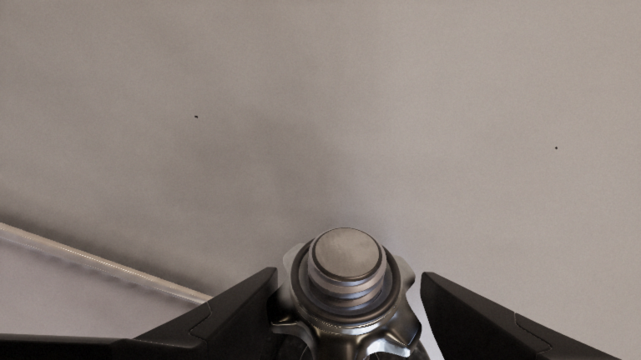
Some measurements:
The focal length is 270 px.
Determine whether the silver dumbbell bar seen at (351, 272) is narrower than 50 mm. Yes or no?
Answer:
Yes
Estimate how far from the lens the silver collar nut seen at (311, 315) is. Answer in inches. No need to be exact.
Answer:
Depth: 3 in.
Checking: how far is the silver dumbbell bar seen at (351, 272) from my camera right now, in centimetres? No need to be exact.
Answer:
8 cm or so.
